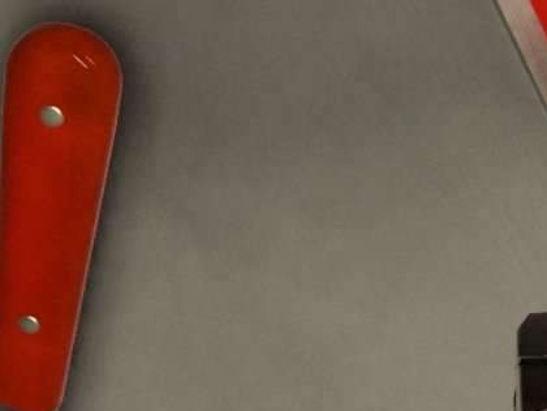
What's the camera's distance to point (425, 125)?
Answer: 10 inches.
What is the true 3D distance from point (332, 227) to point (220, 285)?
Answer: 1 inch.
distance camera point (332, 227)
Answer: 11 inches.
